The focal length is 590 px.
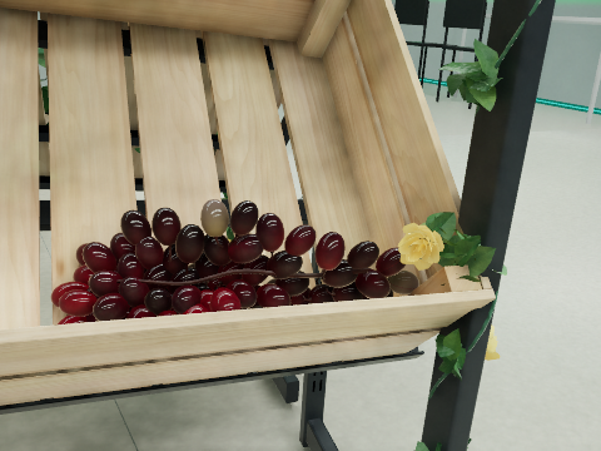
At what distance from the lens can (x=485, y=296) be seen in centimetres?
41.2

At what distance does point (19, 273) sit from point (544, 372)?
909 millimetres

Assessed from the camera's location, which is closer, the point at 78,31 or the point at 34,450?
the point at 78,31

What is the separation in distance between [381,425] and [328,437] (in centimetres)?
13.3

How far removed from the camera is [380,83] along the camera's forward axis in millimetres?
546

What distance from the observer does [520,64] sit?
37.1 cm

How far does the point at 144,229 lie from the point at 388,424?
0.593 metres

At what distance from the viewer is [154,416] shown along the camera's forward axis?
87.5cm

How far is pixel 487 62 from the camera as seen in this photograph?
38.4cm

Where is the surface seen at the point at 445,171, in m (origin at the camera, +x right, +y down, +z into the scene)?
(0.114, -0.043, 0.458)

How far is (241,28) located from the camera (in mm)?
630

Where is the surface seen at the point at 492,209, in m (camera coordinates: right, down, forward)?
(0.134, -0.011, 0.404)

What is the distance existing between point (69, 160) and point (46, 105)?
1.169 ft

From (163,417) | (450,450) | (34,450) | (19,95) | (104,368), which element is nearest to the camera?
(104,368)

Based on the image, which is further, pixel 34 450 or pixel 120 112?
pixel 34 450

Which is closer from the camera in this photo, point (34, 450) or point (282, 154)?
point (282, 154)

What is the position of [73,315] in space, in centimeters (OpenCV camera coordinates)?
(-16.0, 6.3, 42.1)

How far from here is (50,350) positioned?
0.322 metres

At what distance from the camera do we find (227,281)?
0.443 meters

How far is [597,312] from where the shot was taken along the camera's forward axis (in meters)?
1.286

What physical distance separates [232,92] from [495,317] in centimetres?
86.5

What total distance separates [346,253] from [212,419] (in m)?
0.450

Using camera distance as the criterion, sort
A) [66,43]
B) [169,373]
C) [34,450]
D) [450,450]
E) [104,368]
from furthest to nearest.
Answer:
1. [34,450]
2. [66,43]
3. [450,450]
4. [169,373]
5. [104,368]
